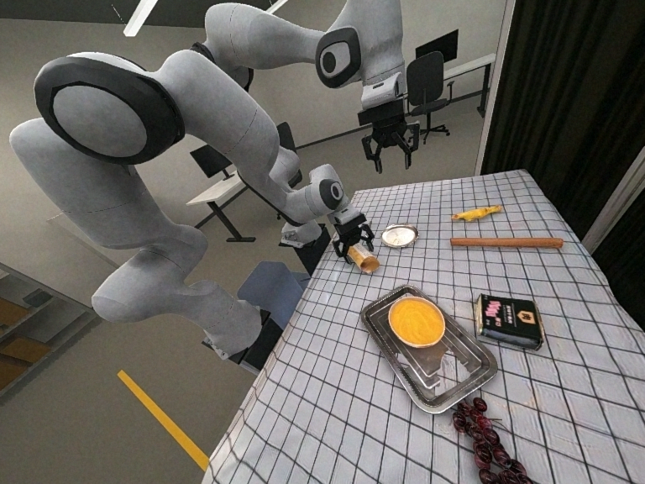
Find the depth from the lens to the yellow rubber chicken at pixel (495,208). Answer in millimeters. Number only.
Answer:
650
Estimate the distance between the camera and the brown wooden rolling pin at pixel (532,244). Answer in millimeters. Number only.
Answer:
514
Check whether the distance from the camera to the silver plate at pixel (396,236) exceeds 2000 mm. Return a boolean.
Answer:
False
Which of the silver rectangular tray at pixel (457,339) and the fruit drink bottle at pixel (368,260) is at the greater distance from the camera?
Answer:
fruit drink bottle
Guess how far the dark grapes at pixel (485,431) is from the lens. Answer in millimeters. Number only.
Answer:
290
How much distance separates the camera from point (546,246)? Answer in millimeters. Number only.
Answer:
505
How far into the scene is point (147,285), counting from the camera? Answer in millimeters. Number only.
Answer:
378
